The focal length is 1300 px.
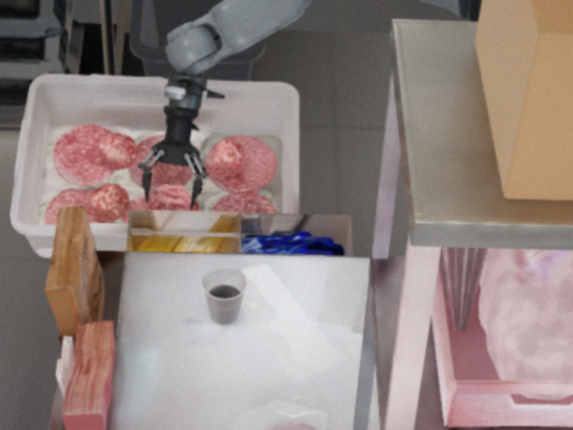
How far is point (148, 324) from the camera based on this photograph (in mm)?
2194

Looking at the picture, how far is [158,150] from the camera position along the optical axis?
8.300 ft

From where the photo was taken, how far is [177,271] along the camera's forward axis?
228.6 cm

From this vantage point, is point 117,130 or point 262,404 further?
point 117,130

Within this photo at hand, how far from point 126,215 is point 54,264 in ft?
1.420

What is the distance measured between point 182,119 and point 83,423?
0.718 m

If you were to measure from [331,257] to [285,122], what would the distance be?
471mm

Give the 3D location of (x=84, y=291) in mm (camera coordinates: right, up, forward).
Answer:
(-339, -127, 2188)

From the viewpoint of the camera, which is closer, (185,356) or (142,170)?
(185,356)

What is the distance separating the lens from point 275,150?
2673mm

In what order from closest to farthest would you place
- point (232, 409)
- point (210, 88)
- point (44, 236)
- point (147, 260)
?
point (232, 409) → point (147, 260) → point (44, 236) → point (210, 88)

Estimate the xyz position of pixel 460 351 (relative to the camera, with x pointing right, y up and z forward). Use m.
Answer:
(0.218, -0.172, 1.630)

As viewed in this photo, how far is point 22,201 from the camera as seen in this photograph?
2.501 m

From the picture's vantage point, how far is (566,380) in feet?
4.894

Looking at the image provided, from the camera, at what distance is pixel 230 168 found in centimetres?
259.7

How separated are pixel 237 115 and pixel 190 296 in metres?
0.588

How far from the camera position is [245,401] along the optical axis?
2086 mm
